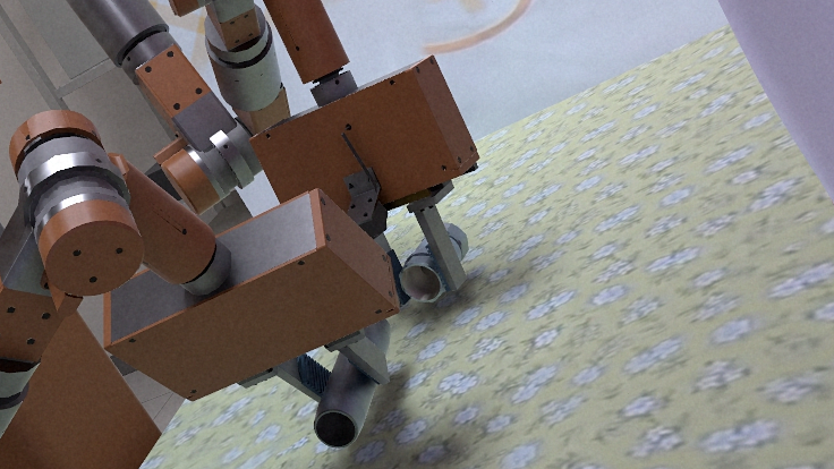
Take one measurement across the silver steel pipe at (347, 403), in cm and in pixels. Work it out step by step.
True span ≈ 3.1 cm
Opposite edges: (323, 394), (367, 412)
Span in the image = √((367 − 323)² + (412 − 394)²) = 48 px
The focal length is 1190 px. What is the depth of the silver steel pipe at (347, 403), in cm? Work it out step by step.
Depth = focal length × true span ÷ span in the image = 1190 × 3.1 ÷ 48 = 76.9 cm
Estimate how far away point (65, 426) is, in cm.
99.9
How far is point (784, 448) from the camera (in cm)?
57.3
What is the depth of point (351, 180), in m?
0.913
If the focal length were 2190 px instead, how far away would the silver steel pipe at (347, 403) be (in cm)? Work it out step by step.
Depth = focal length × true span ÷ span in the image = 2190 × 3.1 ÷ 48 = 141.4 cm
